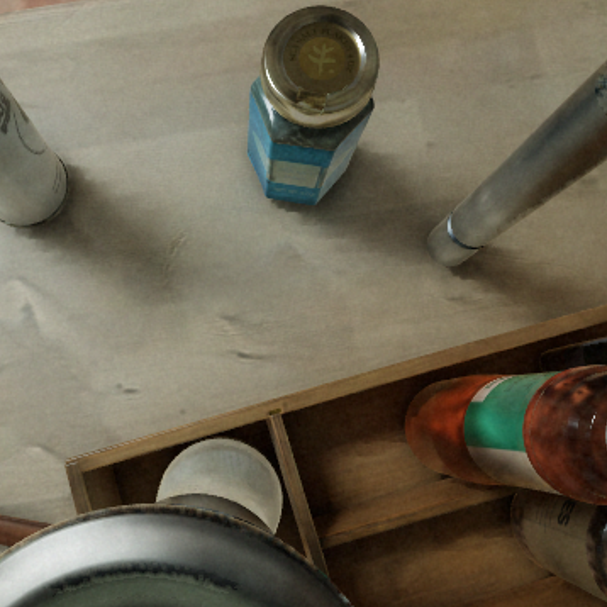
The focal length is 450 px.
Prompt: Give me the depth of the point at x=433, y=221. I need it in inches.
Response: 11.4 in.

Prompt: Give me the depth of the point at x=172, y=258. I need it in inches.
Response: 10.3 in.

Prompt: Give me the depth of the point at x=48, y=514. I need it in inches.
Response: 8.4 in.

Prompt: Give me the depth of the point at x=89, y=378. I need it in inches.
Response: 9.3 in.

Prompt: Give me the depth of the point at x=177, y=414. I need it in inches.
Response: 9.4 in.

